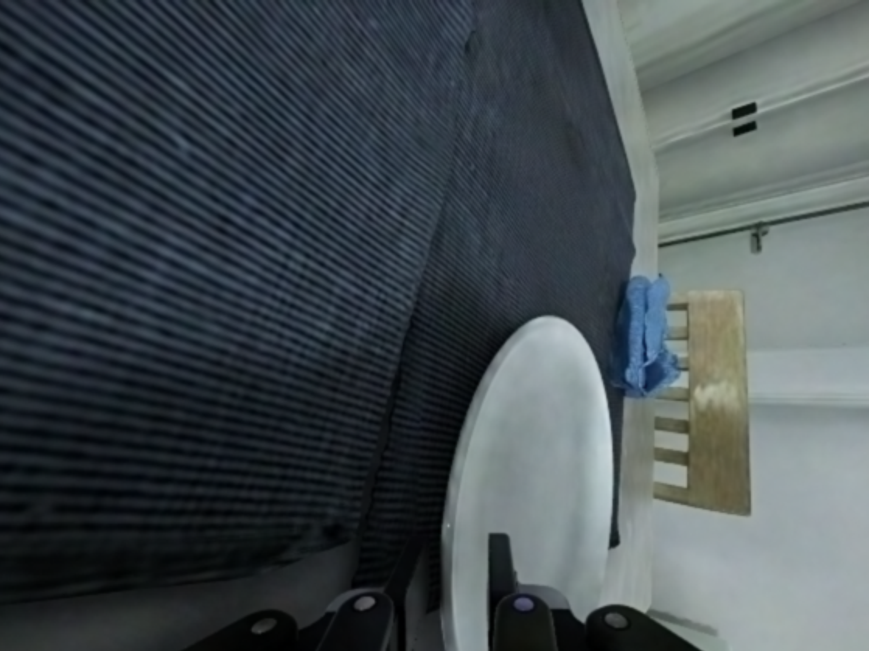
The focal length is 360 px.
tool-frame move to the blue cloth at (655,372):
right 163 mm, then up 71 mm, then forward 206 mm
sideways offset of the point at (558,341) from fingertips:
right 50 mm
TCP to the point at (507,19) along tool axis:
73 mm
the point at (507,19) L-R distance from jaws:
right 21 mm
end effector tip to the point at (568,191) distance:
264 mm
